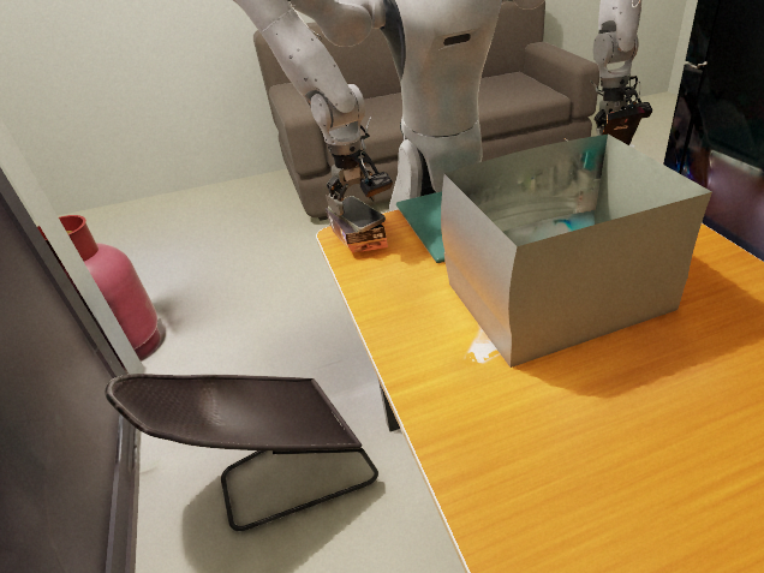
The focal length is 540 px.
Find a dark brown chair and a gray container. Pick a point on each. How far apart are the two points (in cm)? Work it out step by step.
Dark brown chair: at (181, 416), depth: about 141.9 cm
Gray container: at (513, 231), depth: about 129.0 cm
Offset across the image: about 97.2 cm
Depth offset = 141.9 - 129.0 = 12.9 cm
Straight-line distance = sqrt(offset across the image^2 + depth offset^2) = sqrt(97.2^2 + 12.9^2) = 98.1 cm
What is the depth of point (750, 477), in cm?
82.1
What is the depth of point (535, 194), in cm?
121.8
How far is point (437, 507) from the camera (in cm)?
81.6
